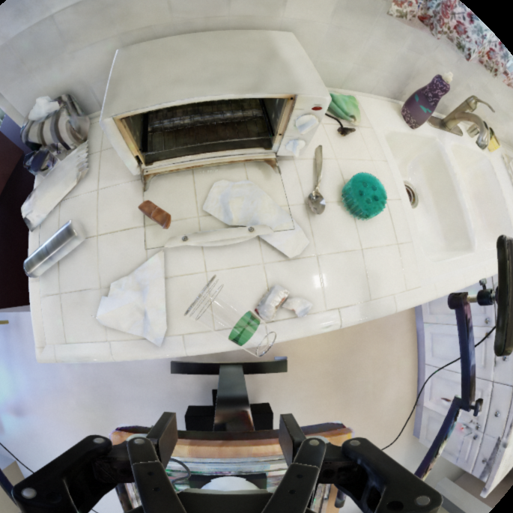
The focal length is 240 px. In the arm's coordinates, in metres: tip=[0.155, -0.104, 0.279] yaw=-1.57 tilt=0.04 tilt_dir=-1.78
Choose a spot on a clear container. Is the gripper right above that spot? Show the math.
Clear container: pixel (234, 318)
Spot straight below the gripper: (225, 342)
Error right in the picture ≈ 0.013 m
Error up in the picture ≈ 0.051 m
Picture right, in the arm's axes = (cos(yaw), sin(yaw)) = (cos(-1.57), sin(-1.57)) = (0.001, -1.000)
Picture up, in the arm's axes = (-sin(yaw), cos(yaw)) = (1.000, 0.001)
Move = error right × picture right + error up × picture up = 0.013 × (0.001, -1.000) + 0.051 × (1.000, 0.001) = (0.051, -0.013) m
Goal = tip + move = (0.155, -0.104) + (0.051, -0.013) = (0.206, -0.117) m
Length of the move = √(0.051² + (-0.013)²) = 0.053 m
Lined up (within 0.02 m)? 0.053 ≥ 0.02, so no
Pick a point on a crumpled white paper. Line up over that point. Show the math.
Crumpled white paper: pixel (145, 317)
Spot straight below the gripper: (225, 342)
Error right in the picture ≈ -0.152 m
Error up in the picture ≈ 0.044 m
Picture right, in the arm's axes = (cos(yaw), sin(yaw)) = (cos(-1.57), sin(-1.57)) = (0.001, -1.000)
Picture up, in the arm's axes = (-sin(yaw), cos(yaw)) = (1.000, 0.001)
Move = error right × picture right + error up × picture up = -0.152 × (0.001, -1.000) + 0.044 × (1.000, 0.001) = (0.044, 0.152) m
Goal = tip + move = (0.155, -0.104) + (0.044, 0.152) = (0.199, 0.048) m
Length of the move = √(0.044² + 0.152²) = 0.158 m
Already lined up (within 0.02 m)? 0.158 ≥ 0.02, so no
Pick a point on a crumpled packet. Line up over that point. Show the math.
Crumpled packet: pixel (276, 296)
Spot straight below the gripper: (225, 342)
Error right in the picture ≈ 0.095 m
Error up in the picture ≈ 0.086 m
Picture right, in the arm's axes = (cos(yaw), sin(yaw)) = (cos(-1.57), sin(-1.57)) = (0.001, -1.000)
Picture up, in the arm's axes = (-sin(yaw), cos(yaw)) = (1.000, 0.001)
Move = error right × picture right + error up × picture up = 0.095 × (0.001, -1.000) + 0.086 × (1.000, 0.001) = (0.086, -0.095) m
Goal = tip + move = (0.155, -0.104) + (0.086, -0.095) = (0.241, -0.199) m
Length of the move = √(0.086² + (-0.095)²) = 0.128 m
Already lined up (within 0.02 m)? 0.128 ≥ 0.02, so no
